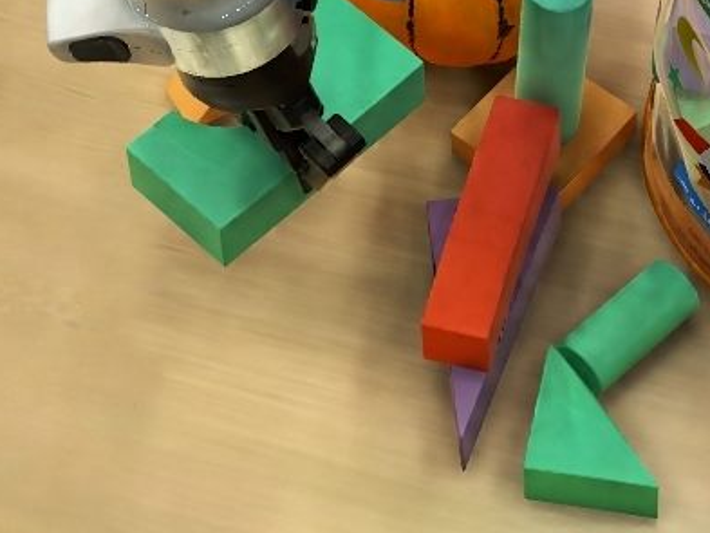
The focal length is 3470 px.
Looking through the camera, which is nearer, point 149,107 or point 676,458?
point 676,458

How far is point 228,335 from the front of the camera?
1.909 m

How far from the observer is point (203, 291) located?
192.5 centimetres

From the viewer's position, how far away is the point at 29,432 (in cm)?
188.5

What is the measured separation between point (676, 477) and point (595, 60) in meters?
0.275

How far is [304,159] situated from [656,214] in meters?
0.224

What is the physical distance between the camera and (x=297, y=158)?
182.3 centimetres

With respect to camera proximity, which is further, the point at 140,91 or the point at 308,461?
the point at 140,91

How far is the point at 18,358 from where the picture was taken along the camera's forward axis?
191.0 centimetres

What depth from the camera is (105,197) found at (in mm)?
1962

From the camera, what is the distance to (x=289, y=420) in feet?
6.163

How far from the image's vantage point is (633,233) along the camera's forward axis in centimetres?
192.8

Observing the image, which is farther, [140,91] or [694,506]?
[140,91]

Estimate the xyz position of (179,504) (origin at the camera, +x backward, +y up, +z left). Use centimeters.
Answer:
(-185.5, -12.7, 9.4)

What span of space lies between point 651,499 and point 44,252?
1.236 feet

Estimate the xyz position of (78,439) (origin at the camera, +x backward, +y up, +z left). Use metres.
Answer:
(-1.880, -0.094, 0.150)

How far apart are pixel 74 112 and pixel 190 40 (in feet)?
1.091
